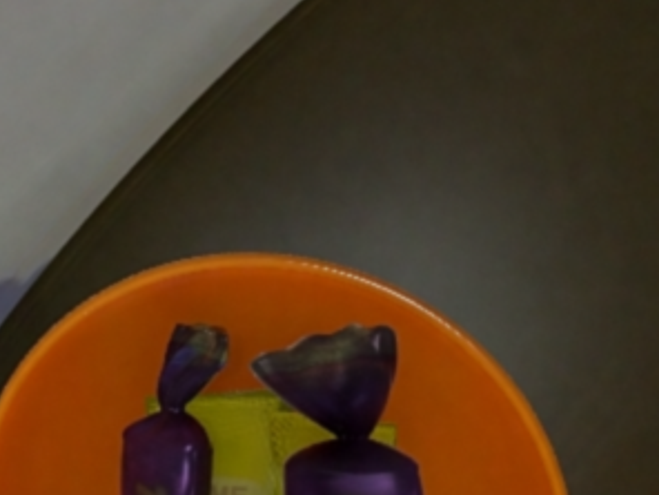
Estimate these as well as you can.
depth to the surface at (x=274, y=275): 0.116 meters
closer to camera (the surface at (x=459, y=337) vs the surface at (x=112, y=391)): The surface at (x=459, y=337)
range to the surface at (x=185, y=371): 0.123 meters
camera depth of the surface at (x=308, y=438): 0.123 meters
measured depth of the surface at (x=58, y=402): 0.123 meters
